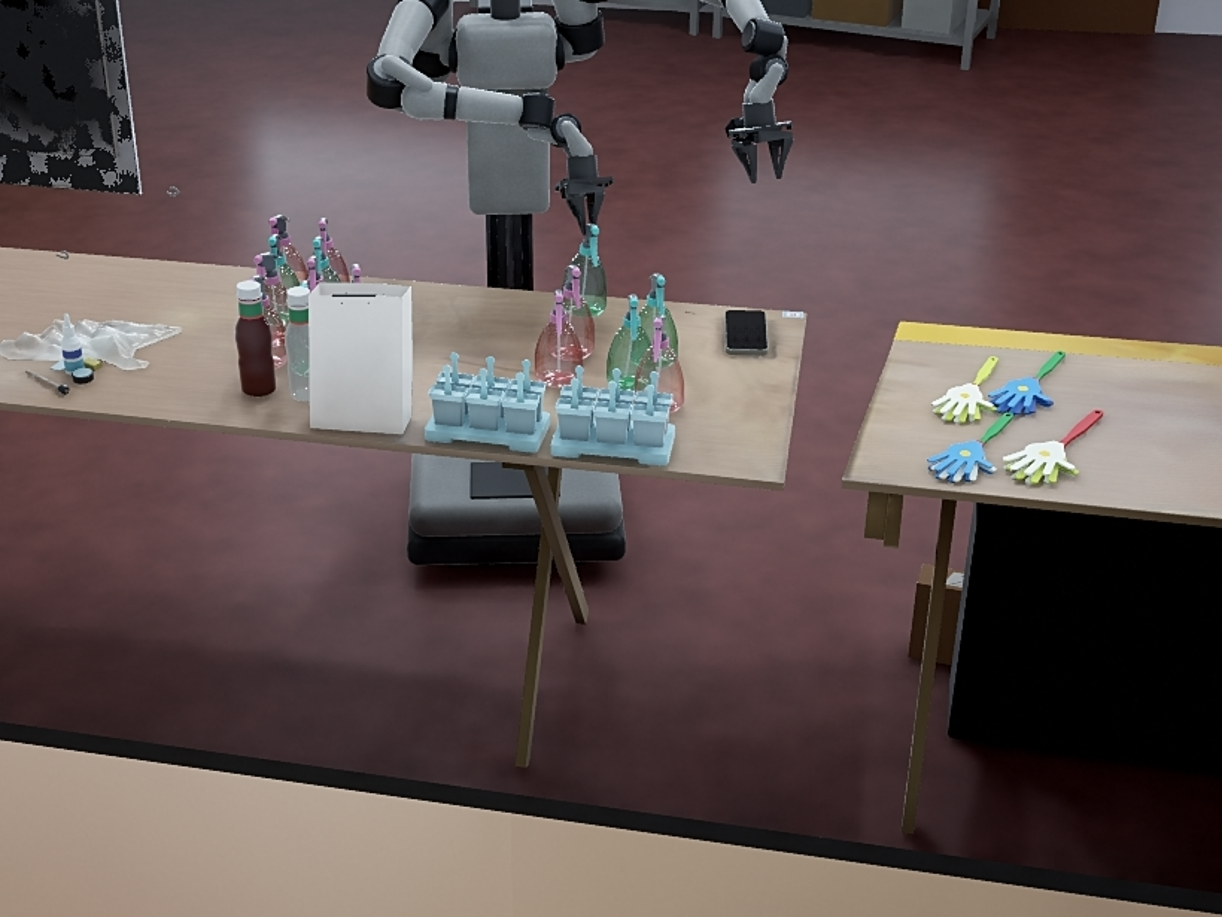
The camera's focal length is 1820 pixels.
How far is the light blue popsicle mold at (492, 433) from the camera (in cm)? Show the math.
Physical size ~ 21.1 cm
Edges: (424, 435), (546, 432)
Size in pixels = sqrt((546 - 424)**2 + (435 - 432)**2) = 122 px
Distance from the camera = focal length * physical size / size in pixels = 1820 * 21.1 / 122 = 314.8 cm
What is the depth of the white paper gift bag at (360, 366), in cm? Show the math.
Physical size ~ 25.7 cm
Edges: (360, 283), (360, 430)
Size in pixels = 430 - 283 = 147 px
Distance from the camera = focal length * physical size / size in pixels = 1820 * 25.7 / 147 = 318.2 cm
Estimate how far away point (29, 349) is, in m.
3.482
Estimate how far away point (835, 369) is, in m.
4.918
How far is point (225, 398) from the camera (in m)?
3.314
